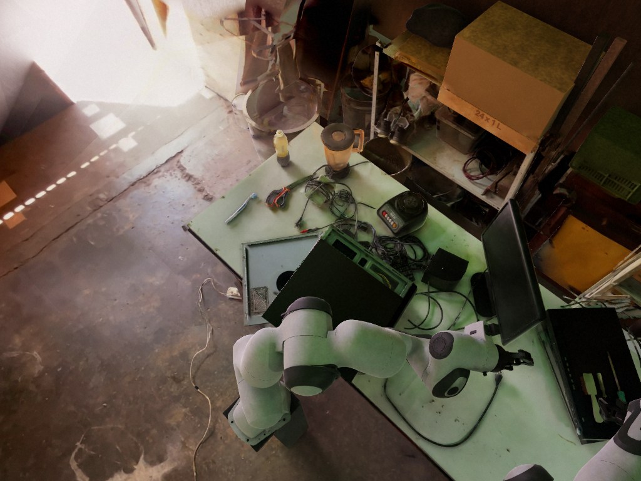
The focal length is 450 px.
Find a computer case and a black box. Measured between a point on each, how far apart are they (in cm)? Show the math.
Computer case: at (379, 267), depth ≈ 158.1 cm
Black box: at (444, 259), depth ≈ 170.7 cm
Offset in the image plane ≈ 26.4 cm
Depth offset = 170.7 − 158.1 = 12.6 cm
Total distance = √(offset in the image plane² + depth offset²) = √(26.4² + 12.6²) = 29.3 cm
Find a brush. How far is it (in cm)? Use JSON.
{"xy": [586, 380], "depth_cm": 145.6}
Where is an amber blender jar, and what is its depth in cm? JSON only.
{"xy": [338, 165], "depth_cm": 194.5}
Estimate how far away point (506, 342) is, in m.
1.53
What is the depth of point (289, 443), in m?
2.08
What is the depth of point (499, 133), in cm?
202.4
